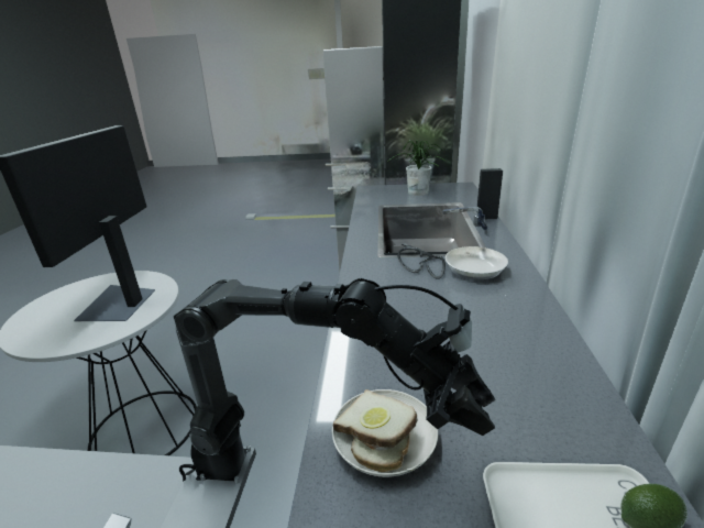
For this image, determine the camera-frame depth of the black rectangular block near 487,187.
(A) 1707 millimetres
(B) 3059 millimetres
(A) 1707 millimetres
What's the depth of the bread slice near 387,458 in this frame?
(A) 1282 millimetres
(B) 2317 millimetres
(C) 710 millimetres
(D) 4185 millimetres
(C) 710 millimetres
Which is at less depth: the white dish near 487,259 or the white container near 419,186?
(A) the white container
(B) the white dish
(B) the white dish
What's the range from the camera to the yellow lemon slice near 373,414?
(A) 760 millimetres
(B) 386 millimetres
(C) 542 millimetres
(A) 760 millimetres
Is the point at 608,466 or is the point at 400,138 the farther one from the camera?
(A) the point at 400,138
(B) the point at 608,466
(A) the point at 400,138
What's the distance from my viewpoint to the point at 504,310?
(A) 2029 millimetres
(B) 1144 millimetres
(B) 1144 millimetres
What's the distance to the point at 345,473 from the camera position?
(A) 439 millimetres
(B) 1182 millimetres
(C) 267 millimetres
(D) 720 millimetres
(D) 720 millimetres
